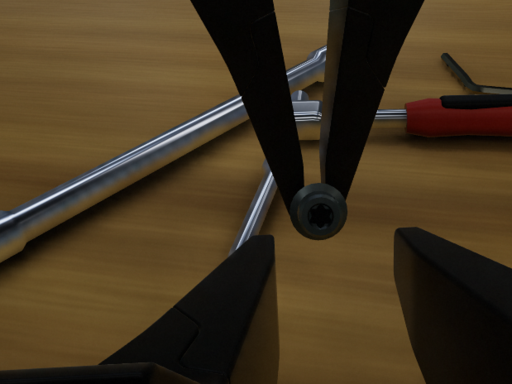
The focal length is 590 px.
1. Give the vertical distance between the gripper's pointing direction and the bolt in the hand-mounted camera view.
1mm up.
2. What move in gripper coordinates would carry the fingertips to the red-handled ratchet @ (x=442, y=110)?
79mm right, 20mm down, 195mm forward.
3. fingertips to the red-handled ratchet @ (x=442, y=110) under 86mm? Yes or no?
No.
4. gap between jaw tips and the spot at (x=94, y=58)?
~364mm.
